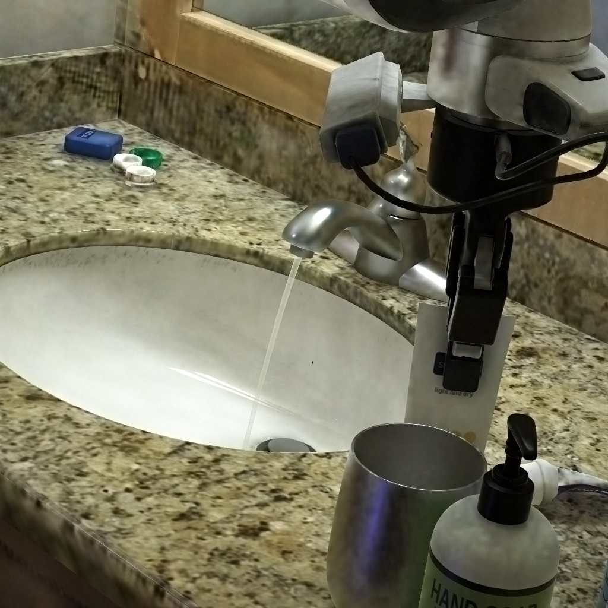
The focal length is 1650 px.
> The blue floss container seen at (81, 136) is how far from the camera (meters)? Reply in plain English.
Approximately 1.658 m.
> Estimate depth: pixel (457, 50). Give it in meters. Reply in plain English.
About 0.911 m.
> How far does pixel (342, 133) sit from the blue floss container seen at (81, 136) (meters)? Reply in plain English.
About 0.820 m, straight-line.
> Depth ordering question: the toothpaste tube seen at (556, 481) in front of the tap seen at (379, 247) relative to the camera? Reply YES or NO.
YES.
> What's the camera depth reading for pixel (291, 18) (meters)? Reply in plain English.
It's about 1.594 m away.
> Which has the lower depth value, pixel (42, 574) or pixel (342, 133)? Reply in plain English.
Pixel (342, 133) is closer to the camera.
